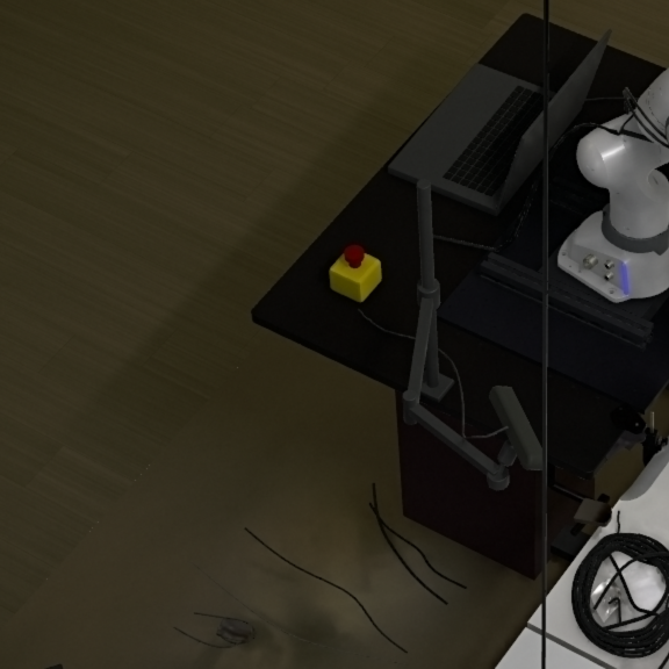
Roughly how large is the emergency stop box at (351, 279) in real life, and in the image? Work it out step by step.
Real size ~ 9.3 cm
Edge pixels: (340, 293), (370, 255)
Size in the image = sqrt((370 - 340)**2 + (293 - 255)**2) = 48 px
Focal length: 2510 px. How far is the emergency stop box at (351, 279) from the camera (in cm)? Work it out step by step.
Depth = focal length * real size / size in the image = 2510 * 9.3 / 48 = 486.3 cm
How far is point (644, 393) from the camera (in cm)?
457.2
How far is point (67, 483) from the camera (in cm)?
550.2
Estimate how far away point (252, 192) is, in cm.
608.5
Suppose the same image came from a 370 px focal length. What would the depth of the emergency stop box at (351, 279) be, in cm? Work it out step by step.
Depth = focal length * real size / size in the image = 370 * 9.3 / 48 = 71.7 cm
